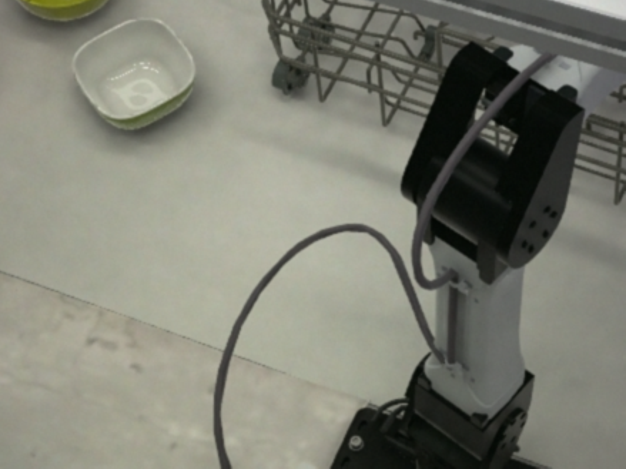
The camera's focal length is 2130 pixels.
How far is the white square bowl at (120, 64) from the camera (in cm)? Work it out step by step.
True size: about 10.3 cm
Opposite edges: (90, 102), (182, 41)
Size in pixels = sqrt((182 - 90)^2 + (102 - 41)^2) = 110 px
Depth = focal length * true size / size in pixels = 2130 * 10.3 / 110 = 199.4 cm
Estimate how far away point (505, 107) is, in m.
1.382
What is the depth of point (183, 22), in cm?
201.2
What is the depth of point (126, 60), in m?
1.975
